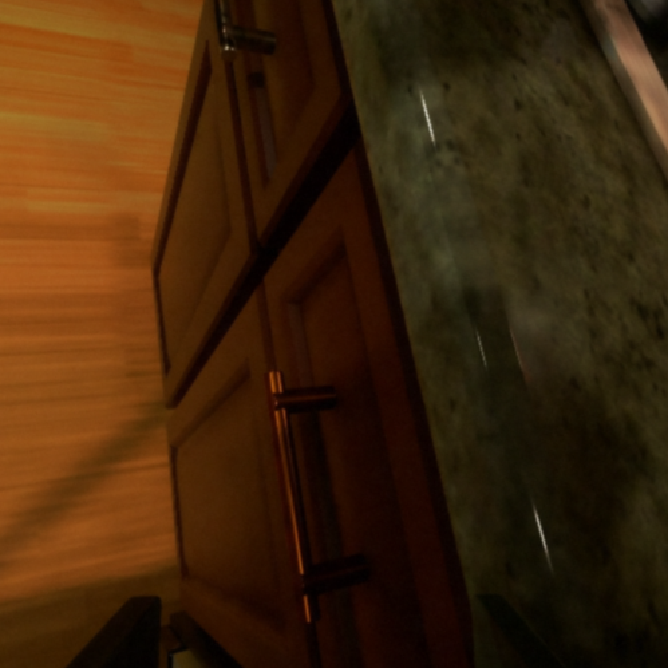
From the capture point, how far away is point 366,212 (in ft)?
0.72

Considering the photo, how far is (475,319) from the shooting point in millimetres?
140

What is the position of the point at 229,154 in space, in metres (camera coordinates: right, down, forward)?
(-0.083, -0.143, 0.415)

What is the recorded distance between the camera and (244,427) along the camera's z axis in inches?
16.39

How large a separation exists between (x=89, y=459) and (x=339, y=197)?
0.84 m

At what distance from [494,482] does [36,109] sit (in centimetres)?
124.8

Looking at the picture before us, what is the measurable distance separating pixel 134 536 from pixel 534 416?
3.008 ft

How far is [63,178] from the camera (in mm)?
1044

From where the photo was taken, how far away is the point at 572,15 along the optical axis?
0.21 m

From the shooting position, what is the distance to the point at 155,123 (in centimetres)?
116.7

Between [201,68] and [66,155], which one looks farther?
[66,155]

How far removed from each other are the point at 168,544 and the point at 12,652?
25.5 cm

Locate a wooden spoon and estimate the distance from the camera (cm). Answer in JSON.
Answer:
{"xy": [641, 74], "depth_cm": 20.0}

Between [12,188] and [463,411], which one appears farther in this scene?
[12,188]

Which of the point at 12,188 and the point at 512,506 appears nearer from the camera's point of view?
the point at 512,506

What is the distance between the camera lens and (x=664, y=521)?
13.9 cm

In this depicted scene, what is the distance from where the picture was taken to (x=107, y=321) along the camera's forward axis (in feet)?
3.25

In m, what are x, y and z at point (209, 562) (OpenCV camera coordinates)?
(-0.136, 0.249, 0.576)
